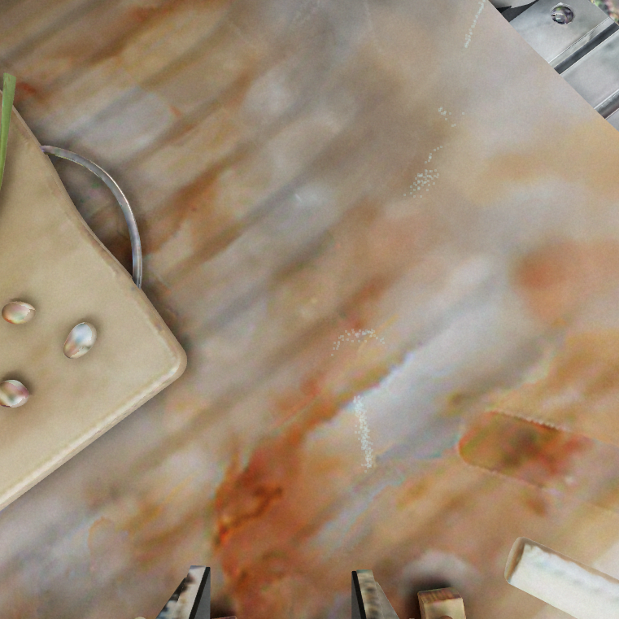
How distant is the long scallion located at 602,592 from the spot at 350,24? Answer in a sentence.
I get 305 millimeters.

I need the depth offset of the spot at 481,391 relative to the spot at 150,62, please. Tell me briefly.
Estimated -45 millimeters.

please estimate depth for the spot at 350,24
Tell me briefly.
Approximately 302 millimeters.

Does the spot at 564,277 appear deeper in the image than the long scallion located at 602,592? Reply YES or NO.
YES.

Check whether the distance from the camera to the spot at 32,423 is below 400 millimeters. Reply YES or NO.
YES.

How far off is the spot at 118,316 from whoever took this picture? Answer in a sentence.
I'd say 280 millimeters.

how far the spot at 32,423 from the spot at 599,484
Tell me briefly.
Straight line: 303 millimeters.

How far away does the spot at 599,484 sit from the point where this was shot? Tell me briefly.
Roughly 273 millimeters.

